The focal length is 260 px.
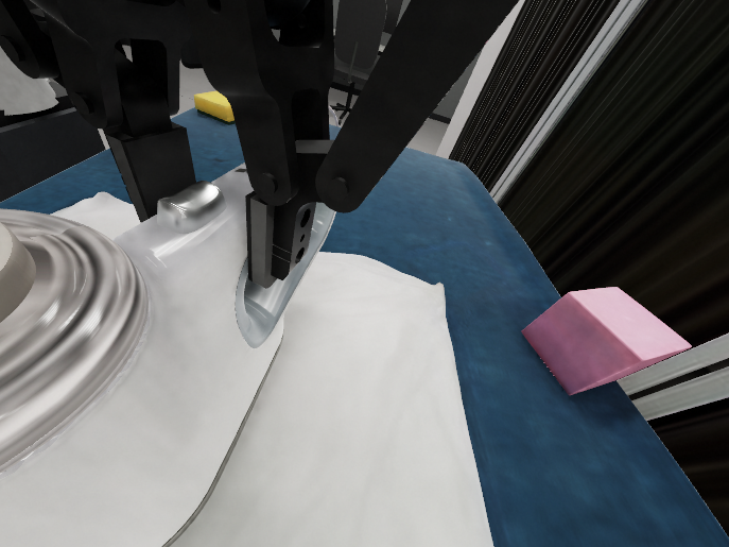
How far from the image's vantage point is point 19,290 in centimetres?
3.6

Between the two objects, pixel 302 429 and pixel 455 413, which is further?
pixel 455 413

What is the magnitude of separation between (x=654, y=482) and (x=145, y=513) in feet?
1.07

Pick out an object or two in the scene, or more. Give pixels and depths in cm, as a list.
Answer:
- pink cube (610, 331): 21.7 cm

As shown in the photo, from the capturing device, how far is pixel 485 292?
1.060ft

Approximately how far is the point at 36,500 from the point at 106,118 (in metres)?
0.09

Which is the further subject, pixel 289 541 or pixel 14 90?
pixel 14 90

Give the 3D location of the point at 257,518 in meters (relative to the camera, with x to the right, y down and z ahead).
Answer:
(-0.053, 0.120, 0.120)

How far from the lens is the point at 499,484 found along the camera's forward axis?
17.4cm

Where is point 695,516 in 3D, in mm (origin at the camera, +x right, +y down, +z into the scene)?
(234, 174, 192)

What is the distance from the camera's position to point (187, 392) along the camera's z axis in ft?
0.22

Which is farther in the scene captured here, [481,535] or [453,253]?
[453,253]

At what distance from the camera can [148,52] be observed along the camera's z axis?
7.4 centimetres

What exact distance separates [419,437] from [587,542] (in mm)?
120

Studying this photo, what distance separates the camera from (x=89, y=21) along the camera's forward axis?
0.178 ft

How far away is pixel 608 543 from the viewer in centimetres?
16.8

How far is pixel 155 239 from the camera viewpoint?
2.73 inches

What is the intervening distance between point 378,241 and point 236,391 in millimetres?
264
